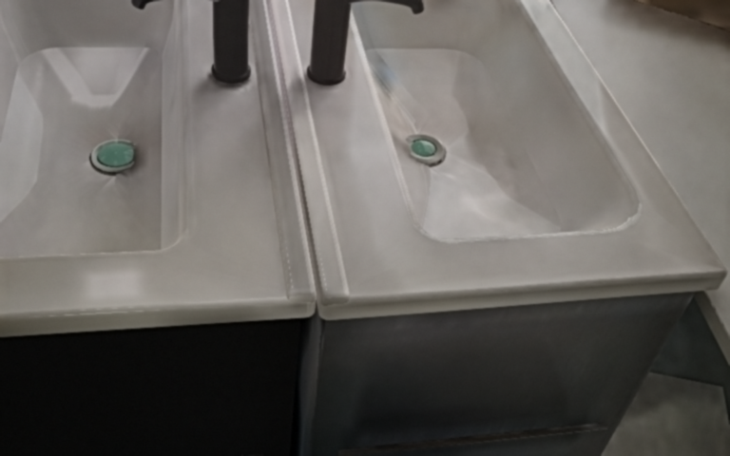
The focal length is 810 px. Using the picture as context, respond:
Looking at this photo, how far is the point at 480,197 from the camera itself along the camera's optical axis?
1.015 metres

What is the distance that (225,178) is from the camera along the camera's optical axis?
2.662 ft

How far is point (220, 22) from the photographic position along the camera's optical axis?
878 mm

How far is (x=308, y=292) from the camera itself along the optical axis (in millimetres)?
708

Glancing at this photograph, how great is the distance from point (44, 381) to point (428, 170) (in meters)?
0.527

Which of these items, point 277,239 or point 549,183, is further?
point 549,183

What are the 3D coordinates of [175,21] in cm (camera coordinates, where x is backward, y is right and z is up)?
(-107.5, -25.2, 27.5)

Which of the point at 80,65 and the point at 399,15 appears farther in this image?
the point at 399,15

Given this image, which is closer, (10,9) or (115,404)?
(115,404)

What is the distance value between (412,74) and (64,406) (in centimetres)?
66.9

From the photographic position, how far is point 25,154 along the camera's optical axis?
973 millimetres

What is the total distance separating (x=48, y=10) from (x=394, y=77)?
0.489m

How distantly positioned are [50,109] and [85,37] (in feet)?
0.446

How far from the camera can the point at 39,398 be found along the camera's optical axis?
77.1 cm

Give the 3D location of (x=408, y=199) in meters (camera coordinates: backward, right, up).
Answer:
(-0.816, 0.044, 0.028)

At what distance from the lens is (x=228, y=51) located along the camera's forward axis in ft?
2.958

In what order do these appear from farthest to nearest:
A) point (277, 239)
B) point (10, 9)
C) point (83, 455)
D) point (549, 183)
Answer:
1. point (10, 9)
2. point (549, 183)
3. point (83, 455)
4. point (277, 239)

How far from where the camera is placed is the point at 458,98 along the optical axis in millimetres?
1164

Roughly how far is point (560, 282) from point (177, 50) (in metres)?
0.556

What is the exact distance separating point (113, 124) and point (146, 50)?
0.149 m

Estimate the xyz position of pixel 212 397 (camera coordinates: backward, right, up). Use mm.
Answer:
(-819, -155, -172)

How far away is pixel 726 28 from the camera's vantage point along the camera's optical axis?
1147mm

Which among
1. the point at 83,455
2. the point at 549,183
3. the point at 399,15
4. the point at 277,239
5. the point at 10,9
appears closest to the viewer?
the point at 277,239
